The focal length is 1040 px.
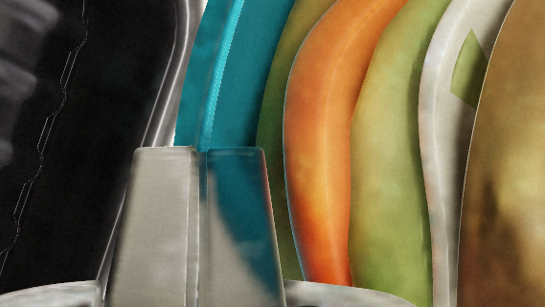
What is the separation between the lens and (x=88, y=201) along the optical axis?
0.240 metres

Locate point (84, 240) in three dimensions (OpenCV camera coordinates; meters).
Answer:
(-0.043, 0.020, 0.238)

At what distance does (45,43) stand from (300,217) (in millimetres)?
144

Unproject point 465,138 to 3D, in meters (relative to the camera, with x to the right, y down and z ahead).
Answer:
(0.022, -0.002, 0.120)

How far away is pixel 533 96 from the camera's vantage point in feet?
0.358

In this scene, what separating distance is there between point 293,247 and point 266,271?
1.78 inches

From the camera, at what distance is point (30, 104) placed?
0.245 meters

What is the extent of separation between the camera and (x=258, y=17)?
0.126 metres

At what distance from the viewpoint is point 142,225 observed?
0.303ft

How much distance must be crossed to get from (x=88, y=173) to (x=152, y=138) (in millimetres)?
17

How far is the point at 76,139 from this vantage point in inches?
9.76

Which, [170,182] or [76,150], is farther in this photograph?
[76,150]

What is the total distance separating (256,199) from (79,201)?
15.1 centimetres

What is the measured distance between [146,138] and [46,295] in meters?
0.162

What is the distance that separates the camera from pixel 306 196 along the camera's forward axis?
116 mm

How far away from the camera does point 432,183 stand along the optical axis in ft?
0.373

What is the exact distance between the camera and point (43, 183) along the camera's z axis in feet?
0.817

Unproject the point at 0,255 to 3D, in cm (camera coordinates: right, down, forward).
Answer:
(-6.5, 2.5, 24.7)
